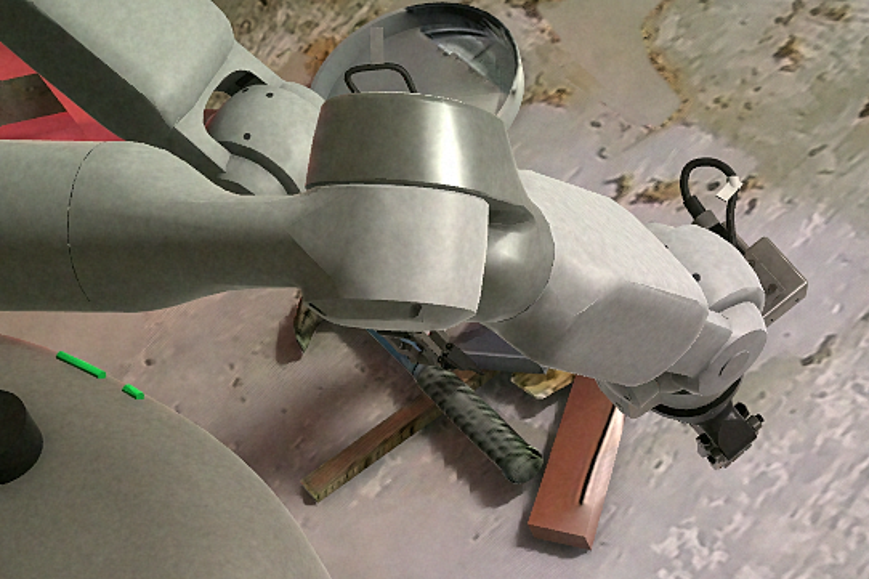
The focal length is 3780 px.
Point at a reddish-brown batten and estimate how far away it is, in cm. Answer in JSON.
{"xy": [565, 512], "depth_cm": 267.6}
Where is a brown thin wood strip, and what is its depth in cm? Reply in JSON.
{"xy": [416, 408], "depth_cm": 278.8}
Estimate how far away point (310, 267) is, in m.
1.84
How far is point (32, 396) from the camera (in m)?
2.55
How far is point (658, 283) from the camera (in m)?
2.03
